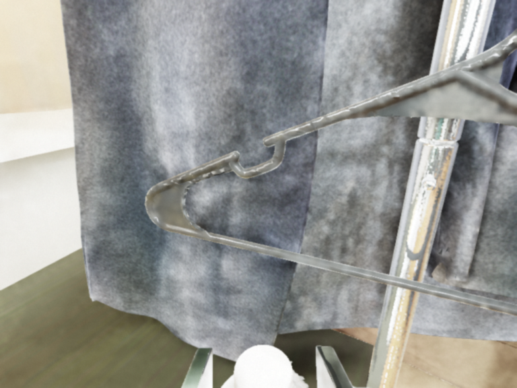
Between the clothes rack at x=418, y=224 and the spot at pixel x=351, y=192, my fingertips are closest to the clothes rack at x=418, y=224.
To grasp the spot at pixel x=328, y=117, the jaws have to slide right.
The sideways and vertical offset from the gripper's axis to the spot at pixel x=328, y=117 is 3.8 centimetres right and 12.8 centimetres up.
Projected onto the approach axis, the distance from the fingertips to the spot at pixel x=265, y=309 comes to 13.3 centimetres.
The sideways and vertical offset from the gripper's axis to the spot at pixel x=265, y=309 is 0.3 centimetres right and 2.1 centimetres down.
